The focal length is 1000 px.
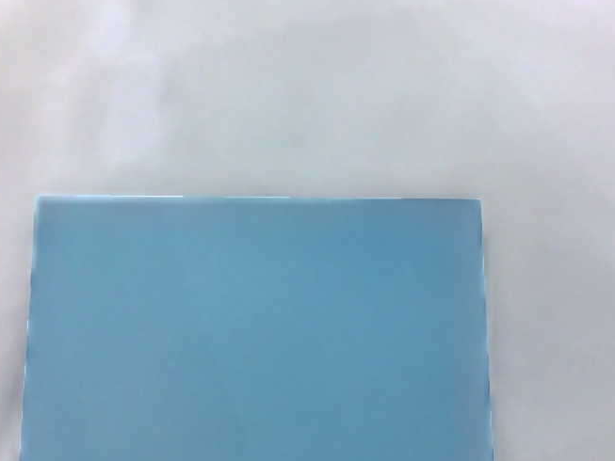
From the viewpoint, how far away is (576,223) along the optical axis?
194 millimetres

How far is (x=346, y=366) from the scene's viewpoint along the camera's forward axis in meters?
0.127

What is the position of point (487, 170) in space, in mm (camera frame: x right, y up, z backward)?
(35, 12, -196)

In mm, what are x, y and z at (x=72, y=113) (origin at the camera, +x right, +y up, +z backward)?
(-46, 23, -195)

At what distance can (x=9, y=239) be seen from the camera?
18.8cm

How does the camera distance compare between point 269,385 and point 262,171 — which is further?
point 262,171

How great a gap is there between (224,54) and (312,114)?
0.021 m

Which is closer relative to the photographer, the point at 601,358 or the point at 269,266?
the point at 269,266

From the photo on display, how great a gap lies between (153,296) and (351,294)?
0.025 metres

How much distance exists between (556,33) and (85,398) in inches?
4.96

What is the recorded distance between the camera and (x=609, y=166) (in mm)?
197

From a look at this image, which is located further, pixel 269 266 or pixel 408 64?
pixel 408 64

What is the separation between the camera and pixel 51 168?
7.56 inches

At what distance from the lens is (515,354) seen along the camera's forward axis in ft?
0.615

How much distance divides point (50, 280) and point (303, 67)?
0.088 m

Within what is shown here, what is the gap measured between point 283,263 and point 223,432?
23mm

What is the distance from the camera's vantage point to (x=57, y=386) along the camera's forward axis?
0.124 meters

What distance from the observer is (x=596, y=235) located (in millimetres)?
194

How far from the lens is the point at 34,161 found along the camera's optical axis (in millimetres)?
192

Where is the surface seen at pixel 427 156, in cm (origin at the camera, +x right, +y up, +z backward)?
(2.3, 1.4, -19.6)
